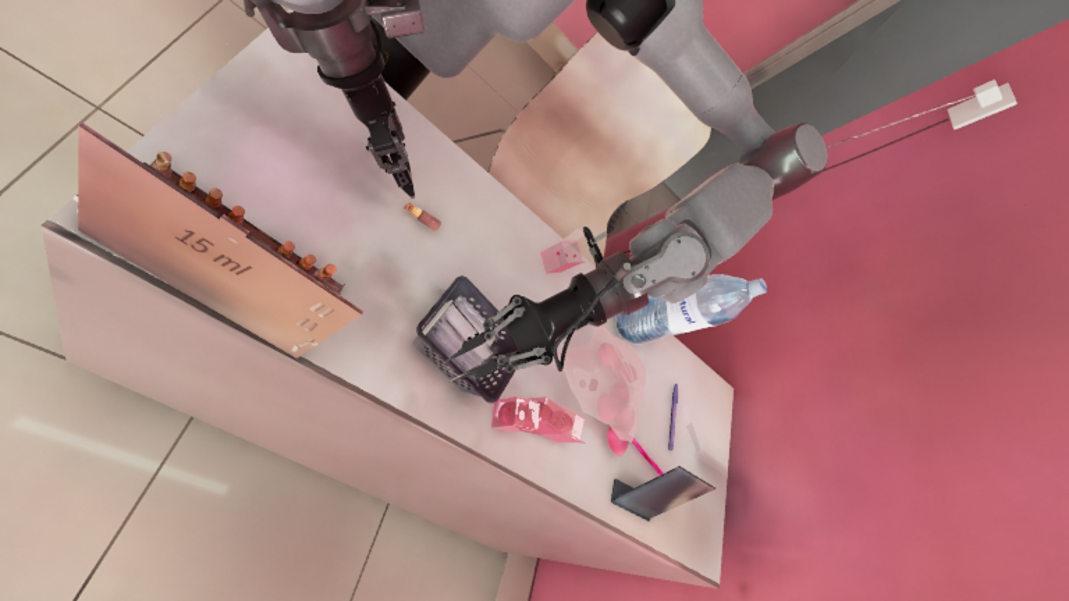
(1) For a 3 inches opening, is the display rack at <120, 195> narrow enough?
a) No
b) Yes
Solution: a)
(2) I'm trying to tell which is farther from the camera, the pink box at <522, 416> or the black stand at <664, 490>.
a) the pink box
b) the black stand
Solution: b)
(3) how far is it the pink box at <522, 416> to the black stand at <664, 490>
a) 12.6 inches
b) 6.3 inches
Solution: a)
